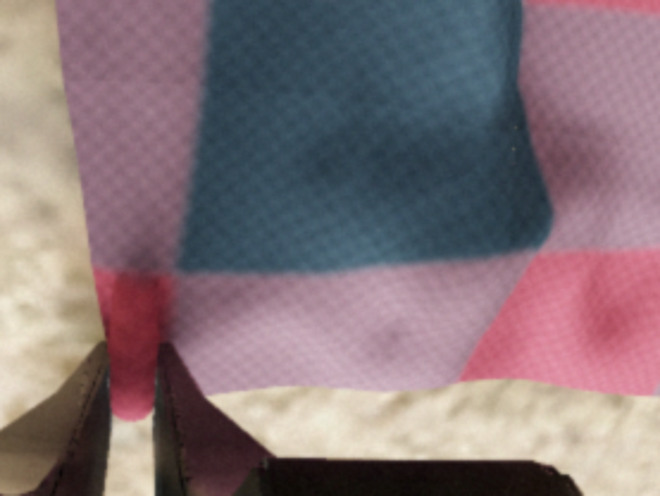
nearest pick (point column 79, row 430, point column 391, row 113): point column 79, row 430
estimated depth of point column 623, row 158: 14.5 centimetres
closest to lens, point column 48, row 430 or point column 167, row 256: point column 48, row 430
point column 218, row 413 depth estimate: 10.0 centimetres
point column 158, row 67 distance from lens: 11.8 centimetres
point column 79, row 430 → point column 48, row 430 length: 0.4 centimetres
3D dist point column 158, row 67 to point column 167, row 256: 3.7 centimetres
